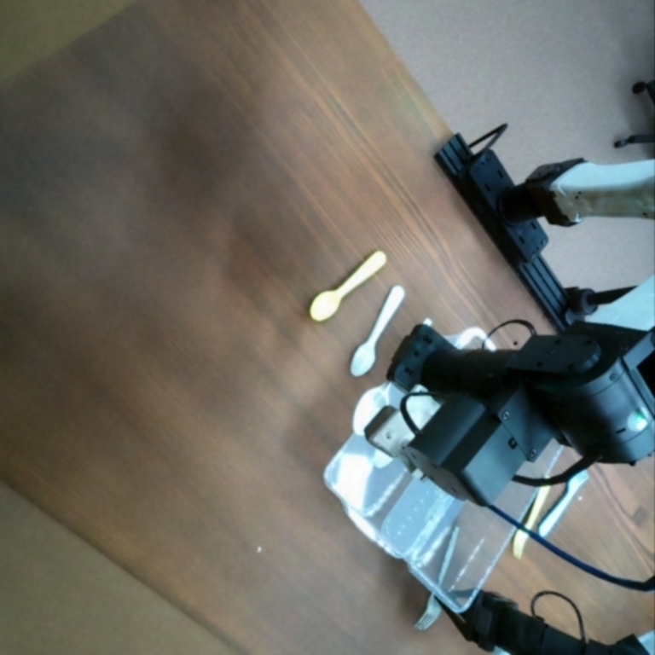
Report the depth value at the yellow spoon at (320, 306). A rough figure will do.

60 centimetres

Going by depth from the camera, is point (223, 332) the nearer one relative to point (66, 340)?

no

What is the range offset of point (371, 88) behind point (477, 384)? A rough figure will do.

32 centimetres

